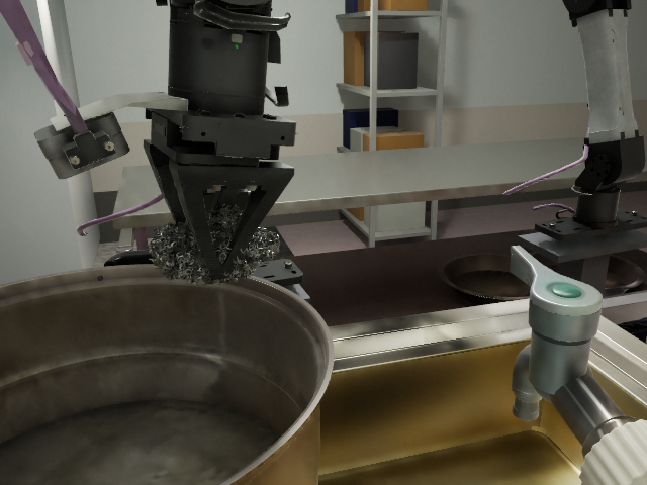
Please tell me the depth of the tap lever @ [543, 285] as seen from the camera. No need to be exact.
0.25 m
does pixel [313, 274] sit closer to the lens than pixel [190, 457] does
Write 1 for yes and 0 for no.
0
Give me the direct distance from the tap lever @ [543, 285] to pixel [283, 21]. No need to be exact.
0.21 m
